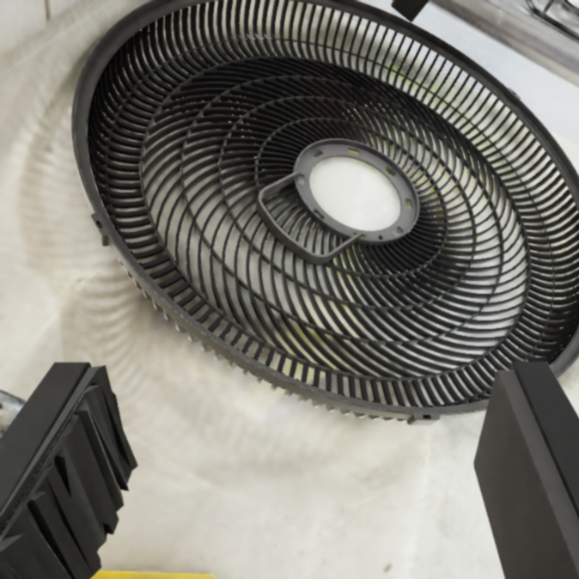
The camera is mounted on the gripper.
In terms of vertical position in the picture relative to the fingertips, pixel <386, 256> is further up.
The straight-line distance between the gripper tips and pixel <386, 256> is 15.7 inches.
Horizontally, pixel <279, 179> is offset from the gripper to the left.
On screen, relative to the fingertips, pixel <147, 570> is lower.
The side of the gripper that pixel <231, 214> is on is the left.
